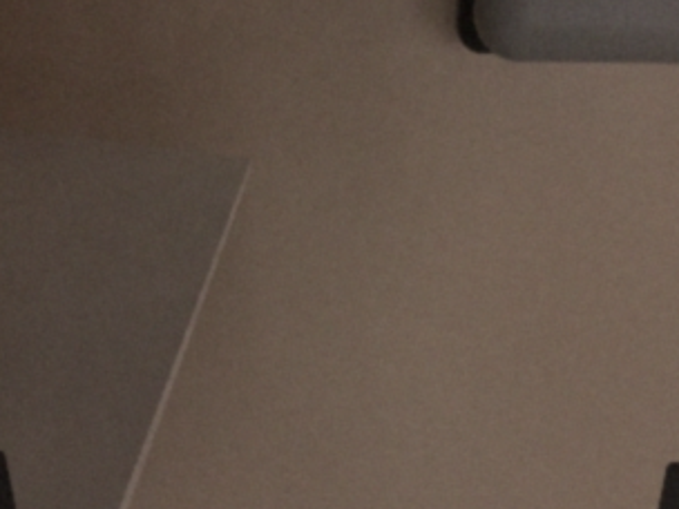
Input: Checking: how far is the spot at pixel column 52, row 340 from my camera right now?
Options: 54.4 centimeters | 28.9 centimeters
Output: 54.4 centimeters
Input: Checking: how far is the spot at pixel column 624, row 117 from my camera right now?
Options: 180.5 centimeters | 43.1 centimeters | 21.0 centimeters | 88.2 centimeters
Output: 88.2 centimeters
Input: Checking: how far is the spot at pixel column 555, row 385 from my camera right now?
Options: 47.7 centimeters | 69.9 centimeters | 102.6 centimeters
Output: 102.6 centimeters
Input: Checking: how far is the spot at pixel column 548, row 217 from my camera right now?
Options: 48.7 centimeters | 93.3 centimeters
Output: 93.3 centimeters
Input: Checking: how far is the spot at pixel column 318, row 476 from my camera right now?
Options: 44.1 centimeters | 28.1 centimeters | 109.0 centimeters | 69.4 centimeters
Output: 109.0 centimeters
Input: Checking: how far is the spot at pixel column 222, row 14 from my camera right now?
Options: 17.8 centimeters | 84.8 centimeters | 184.9 centimeters | 38.8 centimeters
Output: 84.8 centimeters
